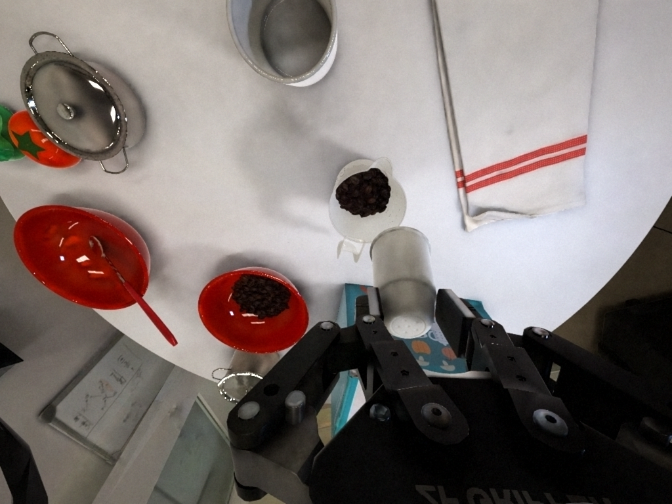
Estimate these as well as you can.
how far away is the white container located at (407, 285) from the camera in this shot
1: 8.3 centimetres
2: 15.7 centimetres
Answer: 2
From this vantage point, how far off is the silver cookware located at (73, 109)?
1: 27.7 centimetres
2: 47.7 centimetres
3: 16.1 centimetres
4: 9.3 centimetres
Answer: 1
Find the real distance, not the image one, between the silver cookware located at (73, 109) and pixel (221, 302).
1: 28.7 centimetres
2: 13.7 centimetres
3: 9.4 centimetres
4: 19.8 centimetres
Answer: 1
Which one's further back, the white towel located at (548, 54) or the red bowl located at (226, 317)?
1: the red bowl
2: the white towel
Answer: 1
